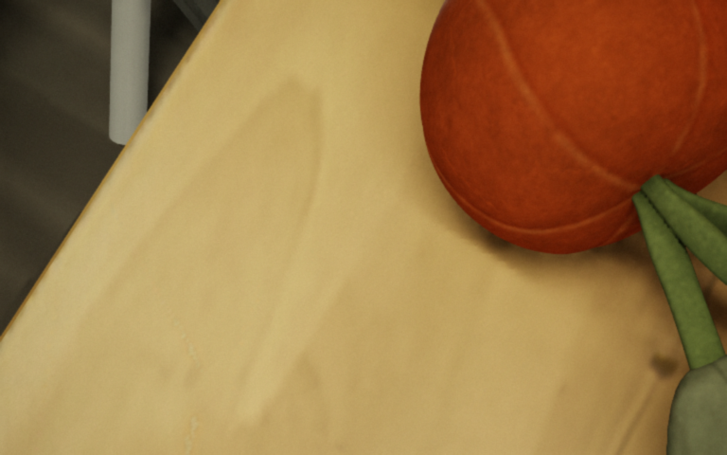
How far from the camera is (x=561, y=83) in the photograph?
0.319 metres

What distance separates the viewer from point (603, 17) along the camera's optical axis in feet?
1.046

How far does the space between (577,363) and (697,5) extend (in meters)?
0.095

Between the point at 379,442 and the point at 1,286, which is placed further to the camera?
the point at 1,286

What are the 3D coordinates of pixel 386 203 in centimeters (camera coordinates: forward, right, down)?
(39.8, 0.6, -0.6)

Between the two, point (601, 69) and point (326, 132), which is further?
point (326, 132)

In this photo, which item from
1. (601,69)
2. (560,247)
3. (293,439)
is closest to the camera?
(601,69)

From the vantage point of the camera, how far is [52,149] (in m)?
1.421

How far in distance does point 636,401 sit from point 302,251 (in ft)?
0.299

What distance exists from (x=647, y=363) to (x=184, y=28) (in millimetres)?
1114

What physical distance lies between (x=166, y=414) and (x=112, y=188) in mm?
64

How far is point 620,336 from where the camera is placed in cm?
37.6

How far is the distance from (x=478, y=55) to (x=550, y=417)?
0.305 ft

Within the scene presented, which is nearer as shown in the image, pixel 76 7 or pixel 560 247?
pixel 560 247

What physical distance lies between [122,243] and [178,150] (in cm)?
2.9

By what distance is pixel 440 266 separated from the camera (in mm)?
390

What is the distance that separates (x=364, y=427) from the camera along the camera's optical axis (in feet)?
1.244

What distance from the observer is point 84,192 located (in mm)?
1400

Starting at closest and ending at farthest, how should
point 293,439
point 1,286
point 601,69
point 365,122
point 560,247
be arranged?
point 601,69 < point 560,247 < point 293,439 < point 365,122 < point 1,286

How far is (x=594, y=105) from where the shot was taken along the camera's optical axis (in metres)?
0.319

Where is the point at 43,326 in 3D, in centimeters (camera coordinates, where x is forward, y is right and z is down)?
(40.3, -8.2, 2.5)

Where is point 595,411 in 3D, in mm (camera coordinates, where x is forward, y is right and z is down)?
(371, 55, 43)

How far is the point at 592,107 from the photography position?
319mm
